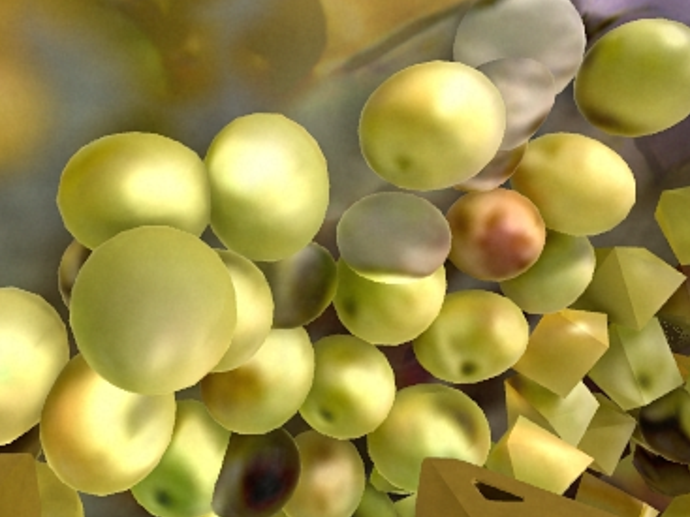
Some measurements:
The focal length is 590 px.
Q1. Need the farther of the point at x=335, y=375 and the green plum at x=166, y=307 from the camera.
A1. The point at x=335, y=375

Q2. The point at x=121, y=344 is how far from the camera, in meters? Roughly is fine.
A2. Roughly 0.12 m

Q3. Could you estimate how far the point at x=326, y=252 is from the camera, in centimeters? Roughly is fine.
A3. Roughly 19 cm

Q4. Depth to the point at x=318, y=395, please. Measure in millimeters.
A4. Roughly 203 mm

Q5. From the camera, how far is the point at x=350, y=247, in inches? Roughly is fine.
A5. Roughly 7 in

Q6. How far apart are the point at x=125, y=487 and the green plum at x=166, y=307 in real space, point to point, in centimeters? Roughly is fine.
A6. Roughly 6 cm

